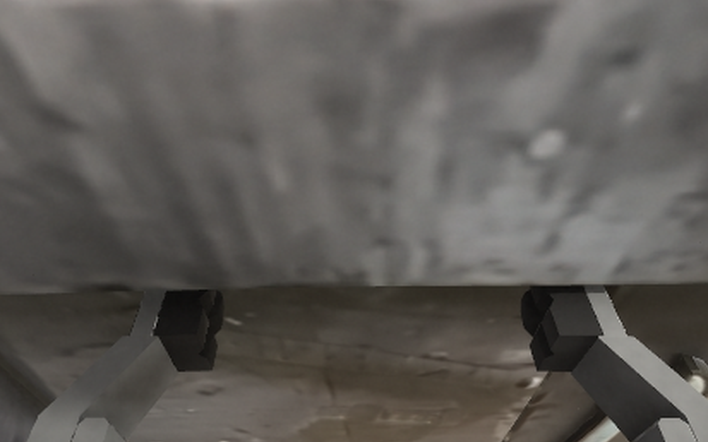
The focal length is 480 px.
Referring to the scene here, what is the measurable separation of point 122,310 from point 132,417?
0.173 ft

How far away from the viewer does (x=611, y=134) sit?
0.076 m

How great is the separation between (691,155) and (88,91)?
0.314ft

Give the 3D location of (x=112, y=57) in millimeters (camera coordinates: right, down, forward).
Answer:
(-33, -23, 63)

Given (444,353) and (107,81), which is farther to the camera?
(444,353)

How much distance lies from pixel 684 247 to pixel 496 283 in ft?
0.123

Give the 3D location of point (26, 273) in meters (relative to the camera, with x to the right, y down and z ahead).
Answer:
(-0.067, 0.010, 0.098)

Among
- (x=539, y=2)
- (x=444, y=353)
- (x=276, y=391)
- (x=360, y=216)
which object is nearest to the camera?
(x=539, y=2)

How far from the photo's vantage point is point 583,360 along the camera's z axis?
112 mm

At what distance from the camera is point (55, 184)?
0.080 m

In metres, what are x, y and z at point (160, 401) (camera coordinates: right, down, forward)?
(-0.081, 0.075, 0.205)

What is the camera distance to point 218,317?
12.1 cm

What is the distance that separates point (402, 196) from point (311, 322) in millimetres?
87

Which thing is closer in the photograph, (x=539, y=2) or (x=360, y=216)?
(x=539, y=2)

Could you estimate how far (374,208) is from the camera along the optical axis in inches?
3.40

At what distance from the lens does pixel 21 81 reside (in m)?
0.066

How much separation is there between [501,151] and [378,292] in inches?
3.08

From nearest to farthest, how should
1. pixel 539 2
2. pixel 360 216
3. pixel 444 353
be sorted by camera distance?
pixel 539 2 < pixel 360 216 < pixel 444 353

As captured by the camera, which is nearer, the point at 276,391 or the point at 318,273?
the point at 318,273

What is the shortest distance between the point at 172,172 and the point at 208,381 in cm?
13.5

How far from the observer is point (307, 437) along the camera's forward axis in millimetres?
241

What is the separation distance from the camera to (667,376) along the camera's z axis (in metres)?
0.099

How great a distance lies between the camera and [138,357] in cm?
10.0
